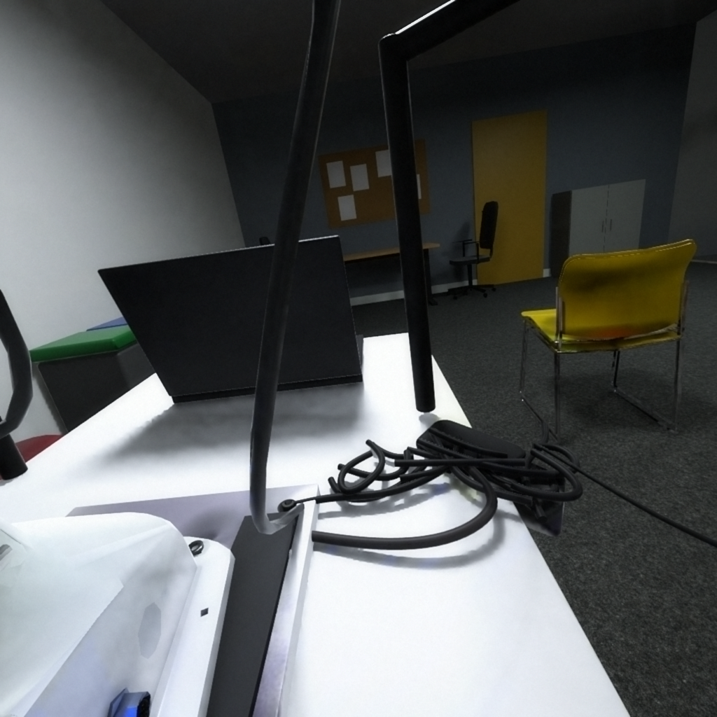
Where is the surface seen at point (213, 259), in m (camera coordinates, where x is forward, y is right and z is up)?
(0.471, -0.191, 0.131)

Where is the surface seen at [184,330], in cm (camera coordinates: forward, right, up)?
(53.2, -25.9, 4.1)

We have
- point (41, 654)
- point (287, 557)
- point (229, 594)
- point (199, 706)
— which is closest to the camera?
point (41, 654)

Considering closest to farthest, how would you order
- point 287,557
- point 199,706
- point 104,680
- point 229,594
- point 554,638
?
point 104,680 < point 199,706 < point 554,638 < point 229,594 < point 287,557

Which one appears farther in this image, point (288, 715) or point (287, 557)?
point (287, 557)

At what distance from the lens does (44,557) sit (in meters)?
0.150

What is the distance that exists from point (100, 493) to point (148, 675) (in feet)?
0.948

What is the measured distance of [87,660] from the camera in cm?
14.3

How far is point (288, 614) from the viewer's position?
22.9cm

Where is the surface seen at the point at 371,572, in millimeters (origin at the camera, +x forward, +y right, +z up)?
(265, 10, -158)

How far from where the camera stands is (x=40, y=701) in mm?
121

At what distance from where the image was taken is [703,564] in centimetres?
98.4

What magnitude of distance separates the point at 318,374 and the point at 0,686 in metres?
0.476

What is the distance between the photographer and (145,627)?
0.185 m

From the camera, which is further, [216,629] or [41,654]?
[216,629]

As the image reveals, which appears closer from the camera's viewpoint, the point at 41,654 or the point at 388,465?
the point at 41,654

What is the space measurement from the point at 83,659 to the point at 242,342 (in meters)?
0.433

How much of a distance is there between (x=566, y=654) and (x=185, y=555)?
238 millimetres

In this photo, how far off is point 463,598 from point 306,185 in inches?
10.35

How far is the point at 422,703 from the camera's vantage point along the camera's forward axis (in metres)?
0.189

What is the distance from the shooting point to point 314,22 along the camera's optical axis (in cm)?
9.3

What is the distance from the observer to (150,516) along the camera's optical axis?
0.757ft

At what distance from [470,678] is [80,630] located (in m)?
0.193
